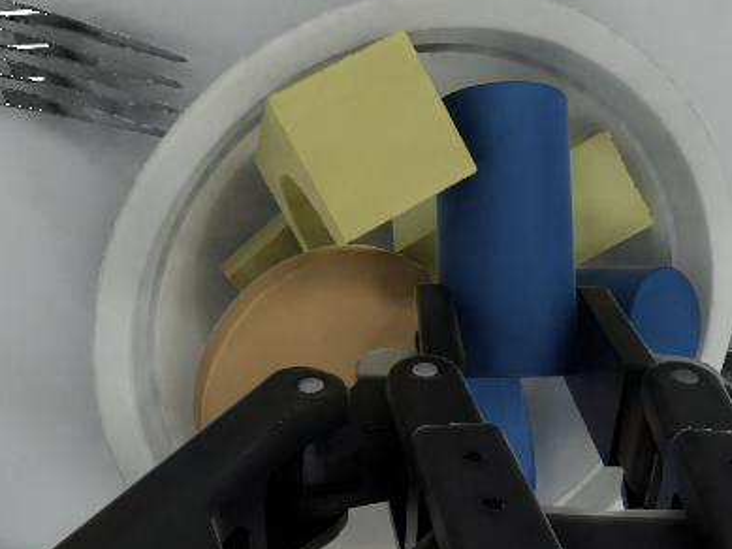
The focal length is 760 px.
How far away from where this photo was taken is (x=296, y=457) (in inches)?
4.61

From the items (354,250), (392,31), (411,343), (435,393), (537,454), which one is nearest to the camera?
(435,393)

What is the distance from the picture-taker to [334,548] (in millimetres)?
197

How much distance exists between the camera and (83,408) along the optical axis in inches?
8.54

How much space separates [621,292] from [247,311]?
0.09 m

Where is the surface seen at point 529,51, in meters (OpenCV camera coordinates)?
(0.035, -0.048, 0.166)

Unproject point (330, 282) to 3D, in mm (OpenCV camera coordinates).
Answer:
(-8, 2, 174)

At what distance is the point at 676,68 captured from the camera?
237 millimetres

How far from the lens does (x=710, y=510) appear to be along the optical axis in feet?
0.29

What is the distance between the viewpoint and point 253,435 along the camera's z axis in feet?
0.34

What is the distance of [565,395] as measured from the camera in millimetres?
225

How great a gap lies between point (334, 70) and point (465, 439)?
0.246 ft

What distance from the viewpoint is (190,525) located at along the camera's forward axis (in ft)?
0.29

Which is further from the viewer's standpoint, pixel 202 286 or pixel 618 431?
pixel 202 286

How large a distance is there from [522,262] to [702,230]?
60 millimetres

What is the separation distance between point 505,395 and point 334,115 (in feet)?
0.35

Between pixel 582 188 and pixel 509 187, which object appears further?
pixel 582 188
